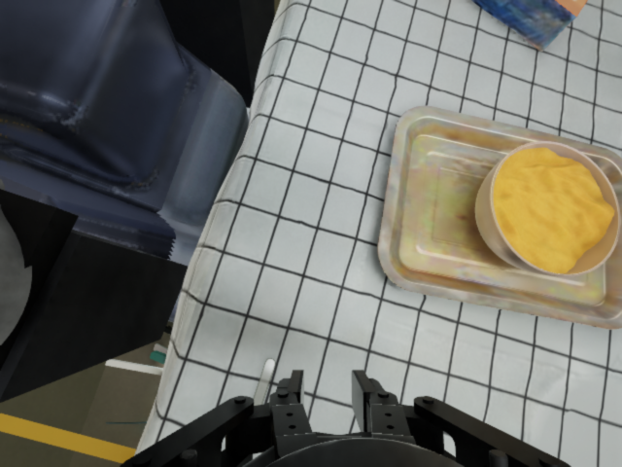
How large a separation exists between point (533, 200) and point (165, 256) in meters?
0.598

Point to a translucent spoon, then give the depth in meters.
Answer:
(262,386), 0.251 meters

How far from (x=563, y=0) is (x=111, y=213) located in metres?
0.712

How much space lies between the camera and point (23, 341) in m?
0.245

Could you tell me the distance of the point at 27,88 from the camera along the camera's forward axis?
25.3 centimetres

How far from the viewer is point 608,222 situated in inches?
10.24

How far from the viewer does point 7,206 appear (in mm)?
238

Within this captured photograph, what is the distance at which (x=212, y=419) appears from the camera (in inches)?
4.59

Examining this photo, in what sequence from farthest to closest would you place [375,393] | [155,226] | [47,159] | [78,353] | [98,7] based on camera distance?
[155,226] → [47,159] → [78,353] → [98,7] → [375,393]

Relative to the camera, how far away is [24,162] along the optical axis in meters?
0.335

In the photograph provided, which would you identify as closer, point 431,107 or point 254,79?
point 431,107

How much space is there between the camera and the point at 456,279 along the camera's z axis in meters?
0.286

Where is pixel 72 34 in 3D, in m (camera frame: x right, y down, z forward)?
(-0.209, -0.174, 0.267)

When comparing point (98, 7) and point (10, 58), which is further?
point (98, 7)

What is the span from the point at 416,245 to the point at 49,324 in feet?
1.095

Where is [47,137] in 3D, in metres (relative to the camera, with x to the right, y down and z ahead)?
(-0.247, -0.090, 0.284)

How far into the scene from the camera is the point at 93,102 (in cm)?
28.3

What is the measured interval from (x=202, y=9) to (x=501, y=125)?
1.443ft
